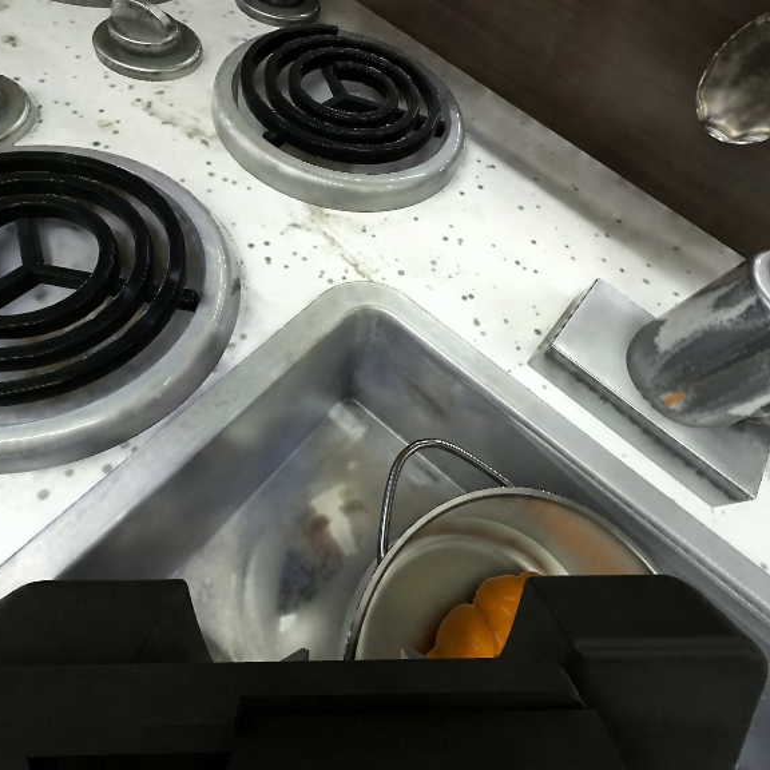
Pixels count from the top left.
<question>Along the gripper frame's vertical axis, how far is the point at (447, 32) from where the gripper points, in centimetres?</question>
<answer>For the arm to point straight at the point at (447, 32), its up/down shift in gripper coordinates is 27.2 cm up.</answer>
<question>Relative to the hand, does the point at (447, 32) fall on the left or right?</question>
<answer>The point at (447, 32) lies to the gripper's right.</answer>
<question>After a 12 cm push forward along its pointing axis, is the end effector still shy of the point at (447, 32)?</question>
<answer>Yes.</answer>
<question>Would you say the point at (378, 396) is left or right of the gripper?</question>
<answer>The point at (378, 396) is positioned to the gripper's right.</answer>
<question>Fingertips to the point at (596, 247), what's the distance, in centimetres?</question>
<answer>The distance separating the point at (596, 247) from the fingertips is 22.0 cm.</answer>
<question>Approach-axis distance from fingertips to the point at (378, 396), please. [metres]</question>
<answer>Counting only the direction the gripper points, the point at (378, 396) is ahead of the jaw tips by 0.093 m.</answer>
